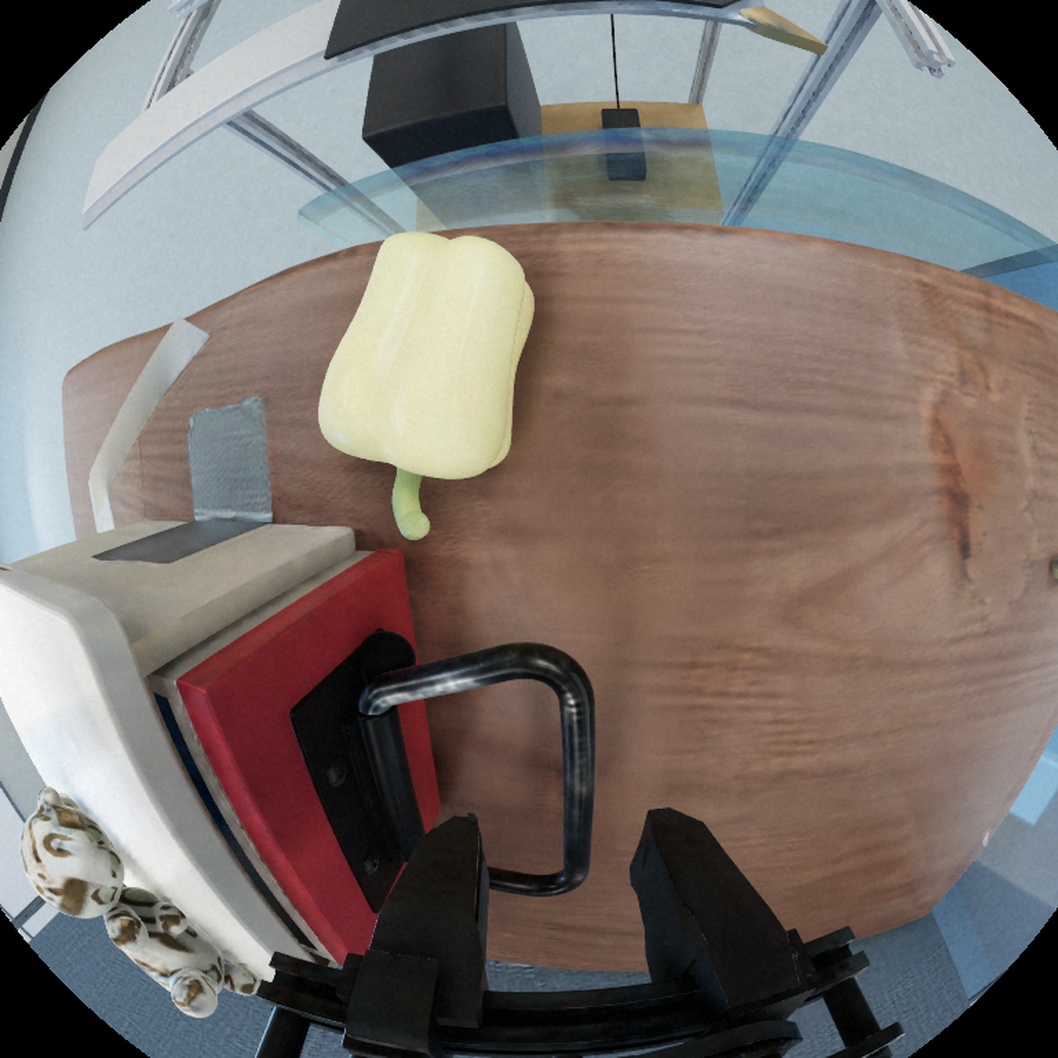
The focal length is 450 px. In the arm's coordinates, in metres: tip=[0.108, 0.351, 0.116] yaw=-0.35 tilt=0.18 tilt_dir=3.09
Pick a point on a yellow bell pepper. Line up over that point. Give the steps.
Yellow bell pepper: pixel (416, 339)
Spot straight below the gripper: (572, 780)
Offset right in the image ~ -0.034 m
Offset up in the image ~ 0.102 m
Image right, in the arm's axes = (cos(yaw), sin(yaw)) = (cos(-0.35), sin(-0.35)) = (0.939, -0.343)
Image up, in the arm's axes = (-sin(yaw), cos(yaw)) = (0.343, 0.939)
Move = offset right * image right + offset up * image up = -0.034 * (0.939, -0.343) + 0.102 * (0.343, 0.939) = (0.003, 0.107) m
Target = tip + move = (0.108, 0.351) + (0.003, 0.107) = (0.111, 0.458) m
Distance to move = sqrt(0.003**2 + 0.107**2) = 0.107 m
Lined up already (within 0.02 m)? 0.107 >= 0.02, so no
